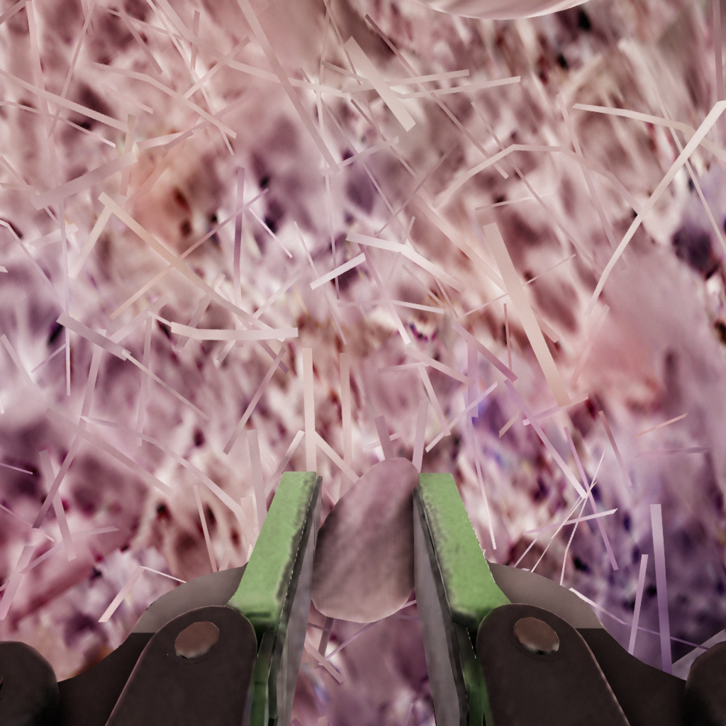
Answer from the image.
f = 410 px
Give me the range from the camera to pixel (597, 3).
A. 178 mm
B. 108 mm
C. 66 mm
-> A
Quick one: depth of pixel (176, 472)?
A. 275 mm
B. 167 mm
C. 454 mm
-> B
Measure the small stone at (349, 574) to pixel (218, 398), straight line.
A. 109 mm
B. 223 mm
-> A
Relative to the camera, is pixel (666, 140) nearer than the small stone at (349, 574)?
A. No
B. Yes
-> A
